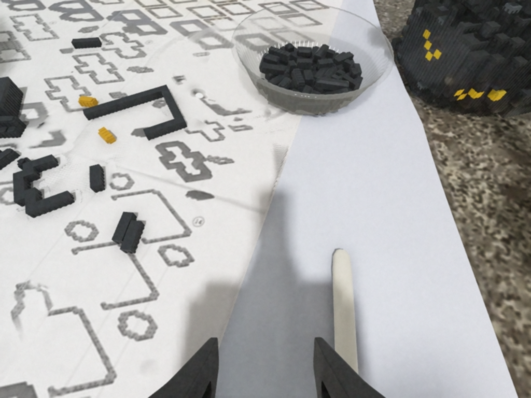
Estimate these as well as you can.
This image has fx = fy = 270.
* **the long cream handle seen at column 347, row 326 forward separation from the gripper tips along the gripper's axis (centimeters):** 4.1
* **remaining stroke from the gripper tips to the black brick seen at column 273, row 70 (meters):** 0.189
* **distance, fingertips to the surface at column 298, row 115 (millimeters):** 207
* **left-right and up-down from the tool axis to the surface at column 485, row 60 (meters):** 0.170 right, then 0.139 up
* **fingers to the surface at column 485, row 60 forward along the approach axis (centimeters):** 13.8
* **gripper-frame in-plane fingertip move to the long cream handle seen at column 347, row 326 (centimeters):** 4.7 right, then 2.3 down
